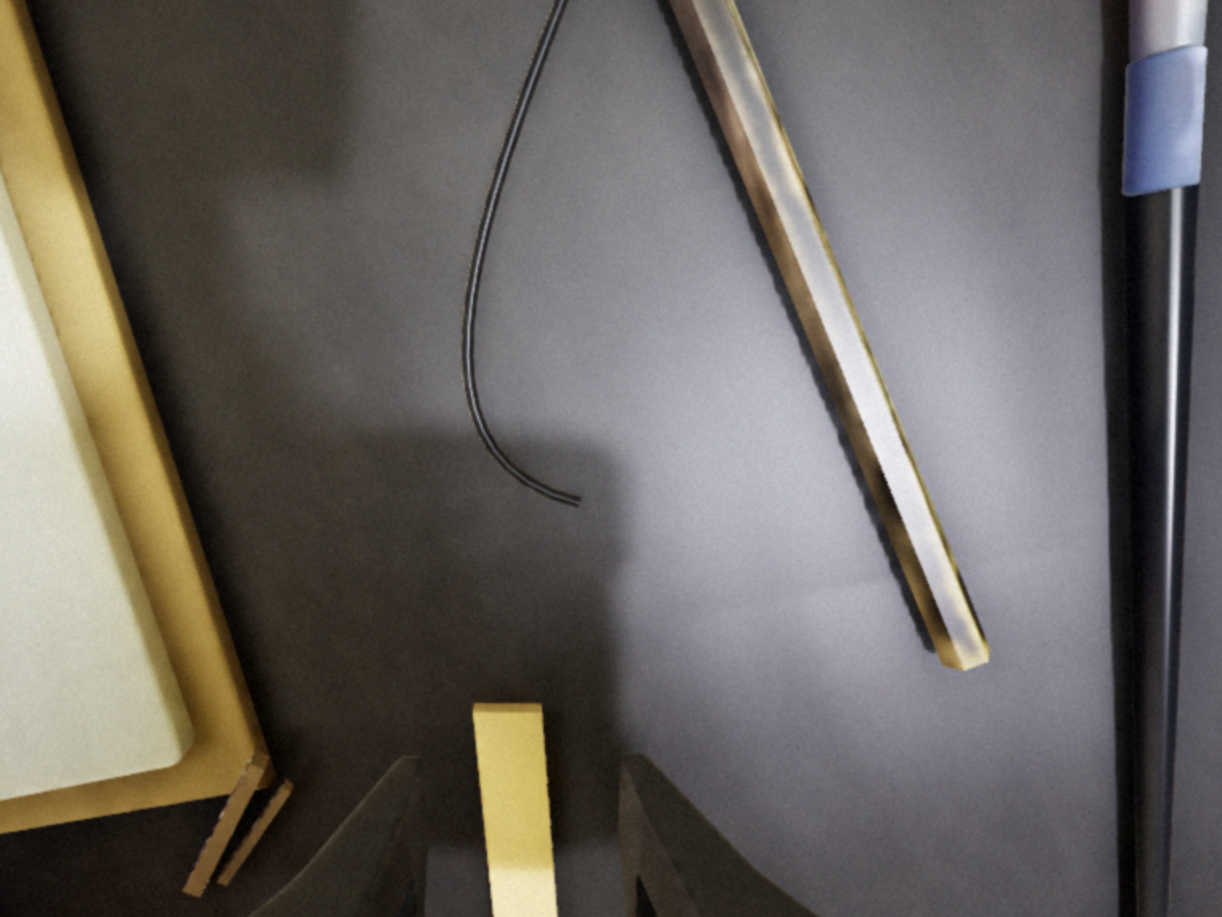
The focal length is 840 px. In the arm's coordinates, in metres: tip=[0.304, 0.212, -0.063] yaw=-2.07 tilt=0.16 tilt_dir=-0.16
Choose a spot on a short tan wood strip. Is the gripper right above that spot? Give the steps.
Short tan wood strip: at (512, 761)
Where the gripper would land: (528, 697)
Error right in the picture ≈ -0.002 m
Error up in the picture ≈ -0.010 m
Picture right, in the arm's axes = (cos(yaw), sin(yaw)) = (cos(-2.07), sin(-2.07)) = (-0.479, -0.878)
Picture up, in the arm's axes = (-sin(yaw), cos(yaw)) = (0.878, -0.479)
Move = error right · picture right + error up · picture up = -0.002 · (-0.479, -0.878) + (-0.010) · (0.878, -0.479) = (-0.008, 0.007) m
New position = tip + move = (0.304, 0.212) + (-0.008, 0.007) = (0.296, 0.219) m
Distance to move = √((-0.008)² + 0.007²) = 0.011 m
Lined up (within 0.02 m)? 0.011 < 0.02, so yes
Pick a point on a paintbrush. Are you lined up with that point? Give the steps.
Paintbrush: at (1156, 189)
Where the gripper would land: (528, 697)
Error right in the picture ≈ 0.080 m
Error up in the picture ≈ 0.074 m
Picture right, in the arm's axes = (cos(yaw), sin(yaw)) = (cos(-2.07), sin(-2.07)) = (-0.479, -0.878)
Picture up, in the arm's axes = (-sin(yaw), cos(yaw)) = (0.878, -0.479)
Move = error right · picture right + error up · picture up = 0.080 · (-0.479, -0.878) + 0.074 · (0.878, -0.479) = (0.027, -0.106) m
New position = tip + move = (0.304, 0.212) + (0.027, -0.106) = (0.331, 0.106) m
Distance to move = √(0.027² + (-0.106)²) = 0.109 m
Lined up (within 0.02 m)? 0.109 ≥ 0.02, so no
